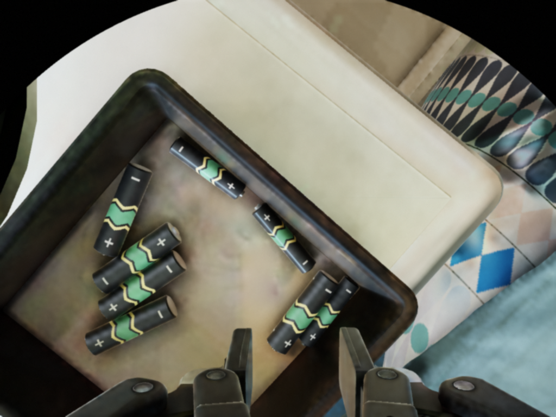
Camera distance of the small battery seen at 299,257? Reply in plain English.
As far as I can tell, the small battery seen at 299,257 is 272 millimeters from the camera.
the depth at the large battery seen at 150,320? Reply in plain English.
As far as I can tell, the large battery seen at 150,320 is 271 millimeters from the camera.
how far away is the spot at pixel 266,83 from the camera in this shot
Reply in plain English.
As far as I can tell, the spot at pixel 266,83 is 292 millimeters from the camera.
